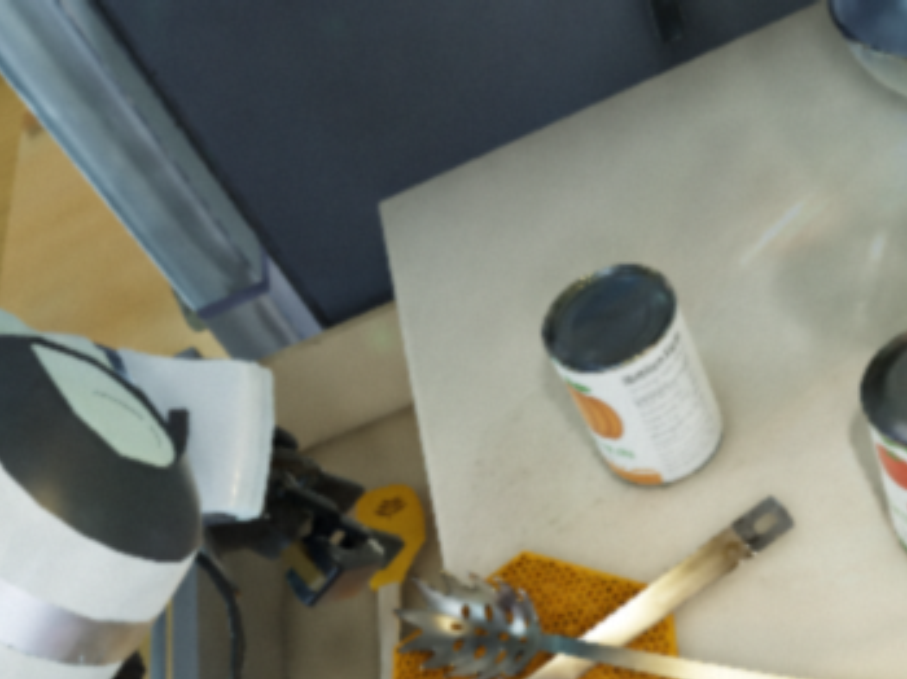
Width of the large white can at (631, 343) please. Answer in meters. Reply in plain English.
The real-world width of the large white can at (631, 343) is close to 0.071 m.
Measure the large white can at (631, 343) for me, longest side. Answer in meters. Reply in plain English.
Measured along its longest side, the large white can at (631, 343) is about 0.133 m.
